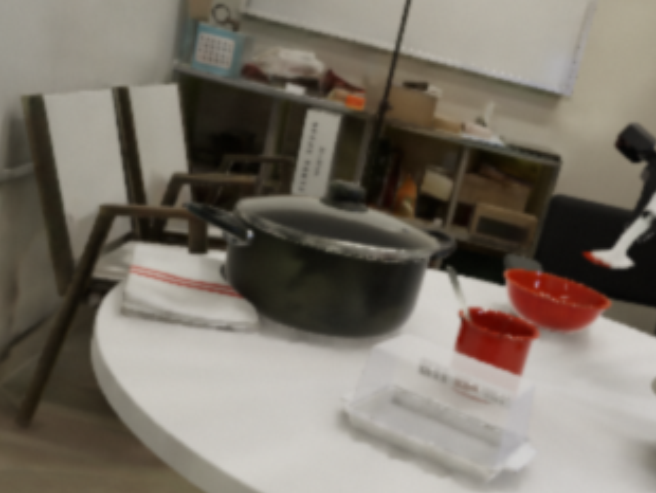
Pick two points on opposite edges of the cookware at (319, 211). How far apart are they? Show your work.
Actual size ≈ 23.1 cm
Edge pixels: (243, 196), (427, 233)
Size in pixels = √((427 − 243)² + (233 − 196)²) = 188 px
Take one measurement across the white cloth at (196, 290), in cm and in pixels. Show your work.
Actual size ≈ 13.1 cm
Edge pixels: (127, 280), (245, 298)
Size in pixels = √((245 − 127)² + (298 − 280)²) = 119 px
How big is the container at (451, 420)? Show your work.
Actual size ≈ 15.7 cm
Edge pixels: (364, 368), (526, 430)
Size in pixels = √((526 − 364)² + (430 − 368)²) = 173 px
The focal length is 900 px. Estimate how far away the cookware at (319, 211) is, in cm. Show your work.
Depth = focal length × actual size / size in pixels = 900 × 23.1 / 188 = 110.6 cm
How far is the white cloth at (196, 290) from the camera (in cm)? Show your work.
Depth = focal length × actual size / size in pixels = 900 × 13.1 / 119 = 99.1 cm
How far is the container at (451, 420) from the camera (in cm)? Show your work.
Depth = focal length × actual size / size in pixels = 900 × 15.7 / 173 = 81.7 cm
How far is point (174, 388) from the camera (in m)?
0.808
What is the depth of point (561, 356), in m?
1.201
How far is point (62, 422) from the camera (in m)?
2.230
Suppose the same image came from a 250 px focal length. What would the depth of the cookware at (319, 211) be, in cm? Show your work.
Depth = focal length × actual size / size in pixels = 250 × 23.1 / 188 = 30.7 cm
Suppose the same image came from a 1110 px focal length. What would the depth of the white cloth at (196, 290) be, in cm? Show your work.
Depth = focal length × actual size / size in pixels = 1110 × 13.1 / 119 = 122.2 cm
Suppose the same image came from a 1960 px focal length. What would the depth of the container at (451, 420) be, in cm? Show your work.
Depth = focal length × actual size / size in pixels = 1960 × 15.7 / 173 = 177.9 cm
